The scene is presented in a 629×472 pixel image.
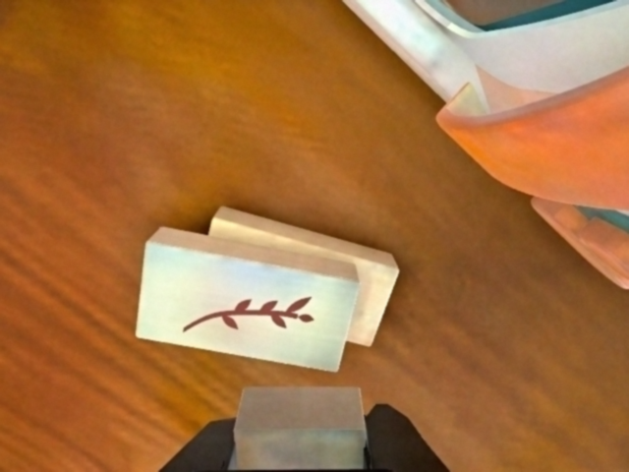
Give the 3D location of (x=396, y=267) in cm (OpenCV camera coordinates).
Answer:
(2.6, 1.0, 15.7)

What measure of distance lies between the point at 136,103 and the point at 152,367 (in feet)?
0.309

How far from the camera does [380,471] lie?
58mm

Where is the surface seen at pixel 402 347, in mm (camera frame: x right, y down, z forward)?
(32, 41, 182)

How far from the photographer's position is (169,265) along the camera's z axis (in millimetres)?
139

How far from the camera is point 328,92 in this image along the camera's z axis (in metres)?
0.153

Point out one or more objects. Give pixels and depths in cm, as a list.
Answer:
- white rectangular block (179, 272): 14.0 cm

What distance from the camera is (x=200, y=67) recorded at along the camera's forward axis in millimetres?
151

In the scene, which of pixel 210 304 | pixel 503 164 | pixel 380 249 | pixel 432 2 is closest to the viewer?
pixel 503 164

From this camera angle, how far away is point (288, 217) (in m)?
0.166

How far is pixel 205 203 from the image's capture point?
0.537ft

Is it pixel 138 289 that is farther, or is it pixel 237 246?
pixel 138 289

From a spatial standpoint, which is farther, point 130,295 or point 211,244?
point 130,295

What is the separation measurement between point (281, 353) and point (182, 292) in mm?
34

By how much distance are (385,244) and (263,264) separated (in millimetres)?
49

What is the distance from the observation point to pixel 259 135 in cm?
15.7

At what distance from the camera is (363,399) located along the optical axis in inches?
7.41

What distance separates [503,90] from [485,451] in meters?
0.147
